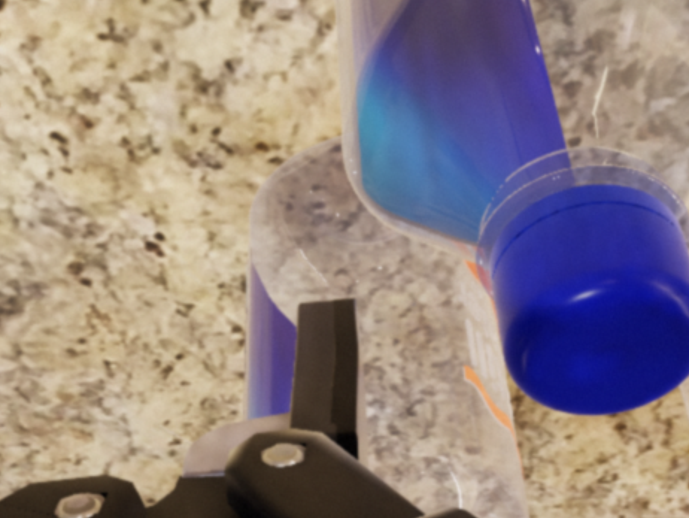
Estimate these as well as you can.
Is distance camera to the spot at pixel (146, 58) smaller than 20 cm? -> nope
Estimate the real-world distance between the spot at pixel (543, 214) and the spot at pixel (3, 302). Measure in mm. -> about 278 mm
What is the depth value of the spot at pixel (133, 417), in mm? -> about 454 mm
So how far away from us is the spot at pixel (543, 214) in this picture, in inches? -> about 6.7 in
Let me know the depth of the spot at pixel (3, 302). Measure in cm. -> about 41.1 cm
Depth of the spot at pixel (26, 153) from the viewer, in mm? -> about 369 mm
